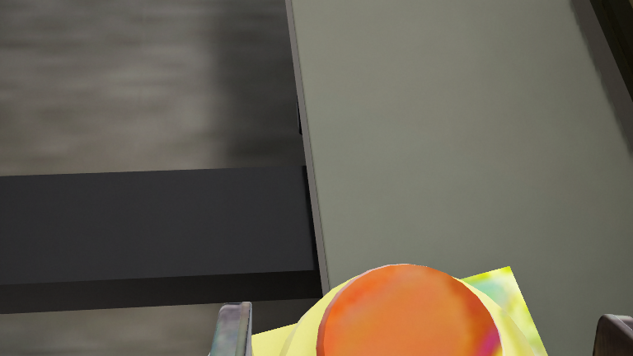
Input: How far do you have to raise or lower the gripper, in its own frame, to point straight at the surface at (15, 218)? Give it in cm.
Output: It's 1.3 cm down.
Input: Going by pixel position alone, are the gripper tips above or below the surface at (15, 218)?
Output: The gripper tips appear below the surface at (15, 218) in the photo.
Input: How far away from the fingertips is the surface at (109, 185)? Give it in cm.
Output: About 18.2 cm.
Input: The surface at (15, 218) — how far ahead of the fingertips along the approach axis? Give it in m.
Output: Roughly 0.132 m.
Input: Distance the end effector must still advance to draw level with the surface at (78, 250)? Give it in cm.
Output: Close to 12.3 cm.
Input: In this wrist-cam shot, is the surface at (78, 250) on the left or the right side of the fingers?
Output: Hmm, left.
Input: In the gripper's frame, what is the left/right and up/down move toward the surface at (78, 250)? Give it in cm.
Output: Go 11.8 cm left and 2.4 cm down.
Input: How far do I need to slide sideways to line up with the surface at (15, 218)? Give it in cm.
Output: Roughly 14.6 cm left for the surface at (15, 218).
